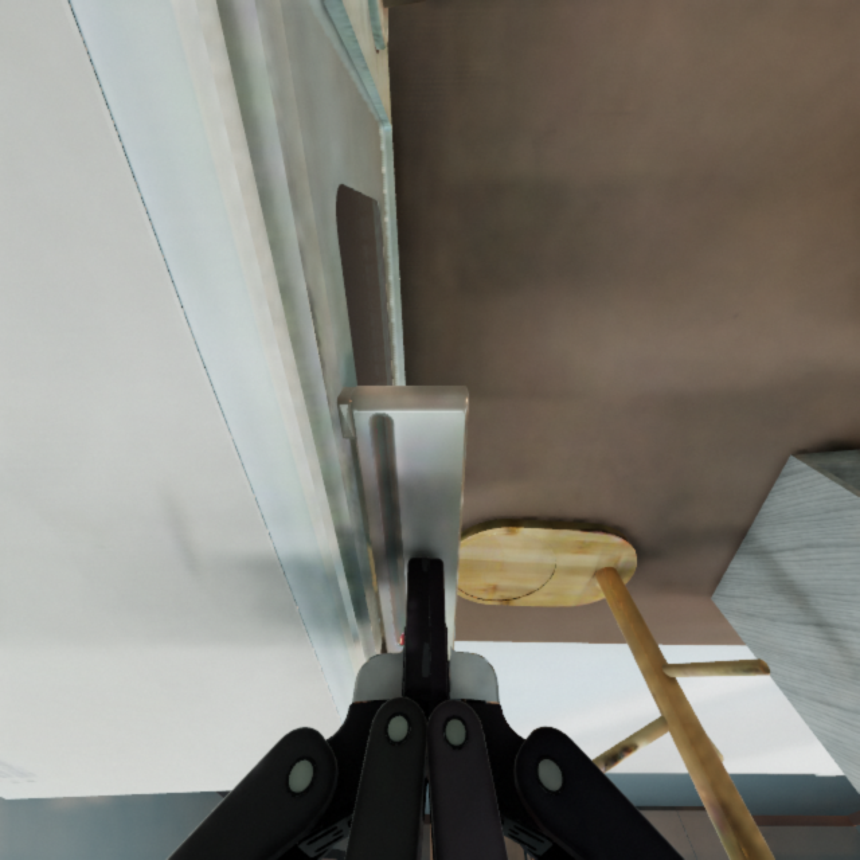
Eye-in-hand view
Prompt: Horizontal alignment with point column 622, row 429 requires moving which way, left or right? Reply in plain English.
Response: In this image, point column 622, row 429 sits on the gripper's right.

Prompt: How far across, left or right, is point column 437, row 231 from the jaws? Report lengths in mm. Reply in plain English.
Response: Compared with the fingertips, point column 437, row 231 sits off to the side by 6 mm right.

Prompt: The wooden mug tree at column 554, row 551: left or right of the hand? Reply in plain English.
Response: Aligning the TCP with the wooden mug tree requires a shift to the right.

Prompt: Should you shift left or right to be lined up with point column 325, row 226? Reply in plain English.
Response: Point column 325, row 226 lies to the gripper's left.

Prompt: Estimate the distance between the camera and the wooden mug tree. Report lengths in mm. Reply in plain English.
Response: Looking through the camera, the wooden mug tree is about 360 mm away.

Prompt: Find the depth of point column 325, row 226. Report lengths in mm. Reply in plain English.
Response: Looking through the camera, point column 325, row 226 is about 77 mm away.

